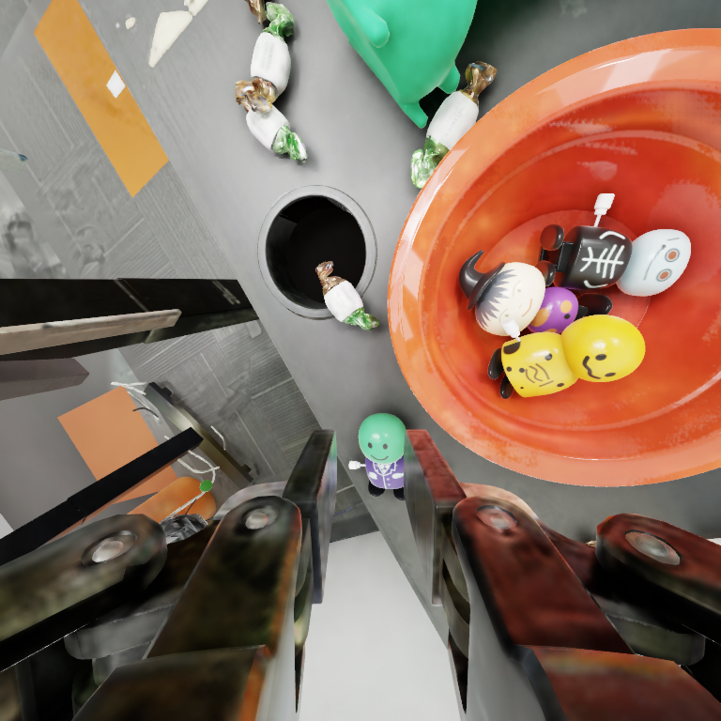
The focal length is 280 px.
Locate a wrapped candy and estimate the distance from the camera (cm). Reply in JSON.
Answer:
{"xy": [274, 77], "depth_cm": 16.0}

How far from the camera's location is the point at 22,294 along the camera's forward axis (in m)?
0.27

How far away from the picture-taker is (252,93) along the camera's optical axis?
0.16 metres

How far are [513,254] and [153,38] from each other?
0.875ft

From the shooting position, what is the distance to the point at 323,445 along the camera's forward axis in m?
0.07

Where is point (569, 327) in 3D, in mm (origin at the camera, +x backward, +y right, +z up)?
(-133, 97, 16)

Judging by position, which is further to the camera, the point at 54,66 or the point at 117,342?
the point at 54,66

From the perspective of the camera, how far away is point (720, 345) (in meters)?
0.13

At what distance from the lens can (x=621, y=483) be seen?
0.437 ft

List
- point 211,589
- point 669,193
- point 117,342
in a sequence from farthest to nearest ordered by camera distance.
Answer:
point 117,342, point 669,193, point 211,589

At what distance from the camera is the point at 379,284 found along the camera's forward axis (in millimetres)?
188

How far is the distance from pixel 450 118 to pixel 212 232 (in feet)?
0.55

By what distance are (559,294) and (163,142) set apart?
27.3 cm

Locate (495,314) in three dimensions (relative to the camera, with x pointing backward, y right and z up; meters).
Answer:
(-0.146, 0.069, 0.024)

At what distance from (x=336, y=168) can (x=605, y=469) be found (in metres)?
0.22

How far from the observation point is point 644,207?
137 mm

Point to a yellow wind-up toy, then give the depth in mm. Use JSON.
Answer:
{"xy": [580, 355], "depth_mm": 124}

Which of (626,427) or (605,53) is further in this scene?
(626,427)

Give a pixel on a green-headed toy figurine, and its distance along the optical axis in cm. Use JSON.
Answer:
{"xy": [379, 433], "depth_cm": 18.4}

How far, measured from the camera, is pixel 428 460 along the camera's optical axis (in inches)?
2.64
